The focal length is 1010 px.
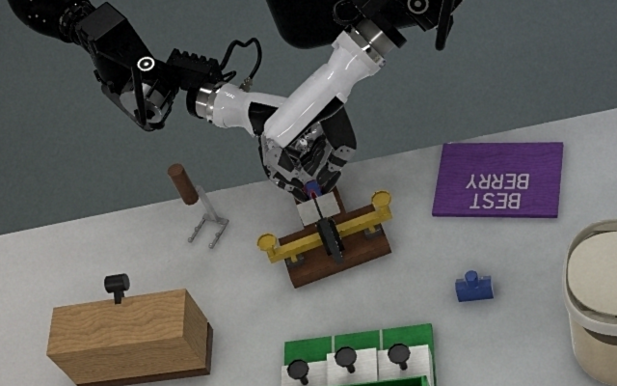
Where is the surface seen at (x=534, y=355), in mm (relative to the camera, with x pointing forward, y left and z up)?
(1095, -245, -176)

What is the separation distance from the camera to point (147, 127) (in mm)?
1339

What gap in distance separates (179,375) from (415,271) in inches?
11.96

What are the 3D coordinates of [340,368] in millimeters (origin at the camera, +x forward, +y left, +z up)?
(1097, -35, -190)

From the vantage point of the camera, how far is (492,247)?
1.195 m

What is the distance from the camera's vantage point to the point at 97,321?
3.784ft

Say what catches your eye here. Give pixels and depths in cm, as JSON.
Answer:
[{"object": "board", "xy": [526, 169], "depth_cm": 124.4}, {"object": "box", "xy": [87, 344], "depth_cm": 113.9}]

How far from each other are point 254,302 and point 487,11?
143.5cm

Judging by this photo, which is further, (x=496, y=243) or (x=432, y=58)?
(x=432, y=58)

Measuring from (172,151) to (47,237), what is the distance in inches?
41.46

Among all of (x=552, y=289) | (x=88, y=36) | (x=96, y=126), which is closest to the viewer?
(x=552, y=289)

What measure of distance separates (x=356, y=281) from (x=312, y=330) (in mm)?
81

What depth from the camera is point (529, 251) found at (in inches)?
46.41

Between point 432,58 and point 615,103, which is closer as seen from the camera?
point 615,103

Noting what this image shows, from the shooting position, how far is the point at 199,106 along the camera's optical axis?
126.9cm

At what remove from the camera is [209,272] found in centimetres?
128.1

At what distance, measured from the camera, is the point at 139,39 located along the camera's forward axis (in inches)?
50.92

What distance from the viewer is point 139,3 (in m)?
2.825
